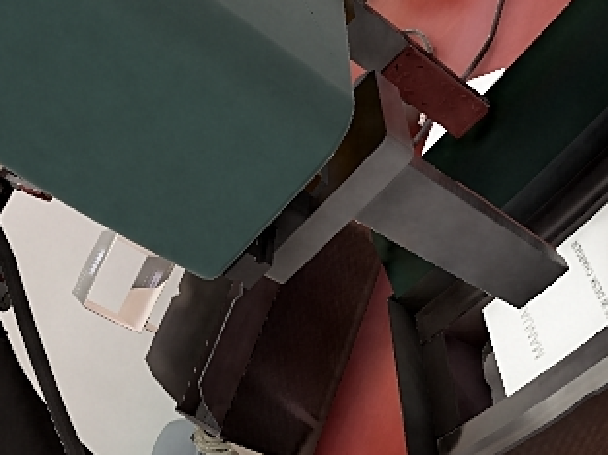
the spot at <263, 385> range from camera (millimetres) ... 387
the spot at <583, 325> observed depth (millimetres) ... 204
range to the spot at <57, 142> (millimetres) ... 80
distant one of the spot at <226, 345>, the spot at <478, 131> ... spot at <226, 345>
